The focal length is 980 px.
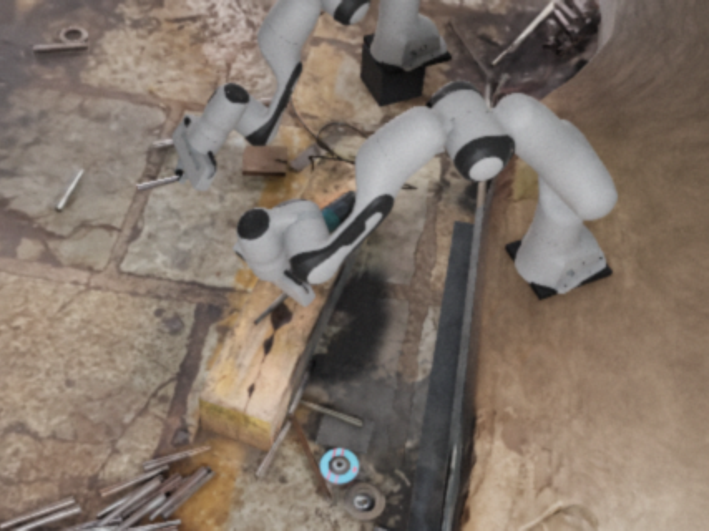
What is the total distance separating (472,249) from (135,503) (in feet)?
3.44

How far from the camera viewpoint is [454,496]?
208.6 cm

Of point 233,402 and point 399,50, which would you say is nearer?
point 233,402

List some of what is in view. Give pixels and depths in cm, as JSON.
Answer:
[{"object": "metal rod", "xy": [17, 520], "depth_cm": 201.8}, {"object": "grey steel bar", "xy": [444, 364], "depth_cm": 231.7}, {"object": "brown wooden block", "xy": [268, 160], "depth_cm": 268.6}, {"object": "blue grinding disc", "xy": [346, 477], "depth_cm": 212.0}]

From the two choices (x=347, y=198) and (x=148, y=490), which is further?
(x=347, y=198)

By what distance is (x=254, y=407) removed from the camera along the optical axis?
207.2 cm

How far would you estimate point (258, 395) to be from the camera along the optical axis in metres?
2.09

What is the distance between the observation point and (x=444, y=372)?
230.3 centimetres

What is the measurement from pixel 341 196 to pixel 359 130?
1.536 ft

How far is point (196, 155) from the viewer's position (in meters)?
2.45

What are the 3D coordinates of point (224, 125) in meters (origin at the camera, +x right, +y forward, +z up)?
(-0.316, 2.392, 0.342)

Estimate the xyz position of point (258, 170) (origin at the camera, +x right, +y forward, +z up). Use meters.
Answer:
(-0.261, 2.660, 0.259)

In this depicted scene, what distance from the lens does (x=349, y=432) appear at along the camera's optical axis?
7.189 feet

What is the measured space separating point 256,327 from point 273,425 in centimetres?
23.5

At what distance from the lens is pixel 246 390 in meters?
2.10

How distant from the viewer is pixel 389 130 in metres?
1.85

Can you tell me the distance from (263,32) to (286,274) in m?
0.64
